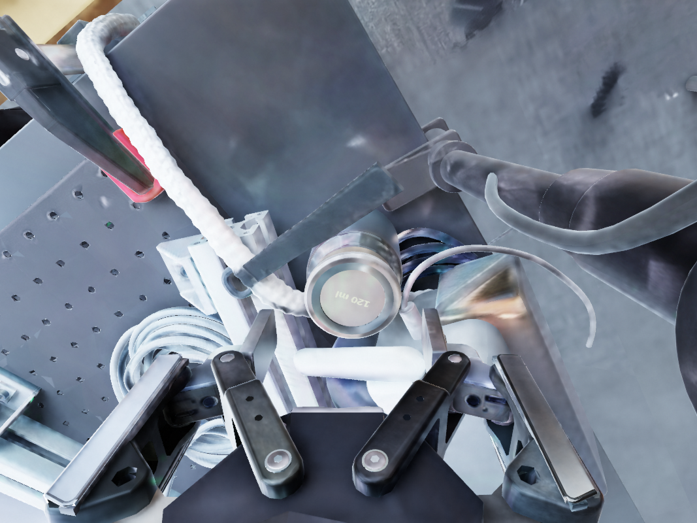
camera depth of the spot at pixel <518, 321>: 0.223 metres
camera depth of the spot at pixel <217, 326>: 0.291 metres
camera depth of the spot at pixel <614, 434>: 1.434 metres
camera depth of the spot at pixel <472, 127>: 0.997 metres
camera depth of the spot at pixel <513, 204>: 0.136 metres
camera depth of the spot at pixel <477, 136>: 1.006 metres
